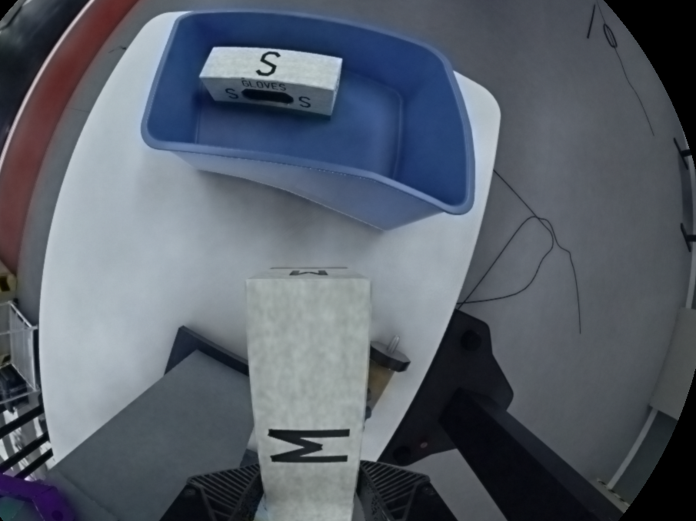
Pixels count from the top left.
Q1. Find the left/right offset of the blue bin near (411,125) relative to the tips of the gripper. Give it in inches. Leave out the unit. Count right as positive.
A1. 4

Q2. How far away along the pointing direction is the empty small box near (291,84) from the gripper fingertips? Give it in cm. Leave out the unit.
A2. 5

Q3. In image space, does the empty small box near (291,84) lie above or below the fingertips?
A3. above

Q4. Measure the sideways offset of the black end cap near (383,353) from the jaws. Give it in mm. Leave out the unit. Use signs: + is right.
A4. 72

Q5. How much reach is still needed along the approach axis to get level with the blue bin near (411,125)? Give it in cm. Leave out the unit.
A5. 9

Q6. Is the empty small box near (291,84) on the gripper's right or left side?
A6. left

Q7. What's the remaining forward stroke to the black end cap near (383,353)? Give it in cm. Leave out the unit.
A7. 12

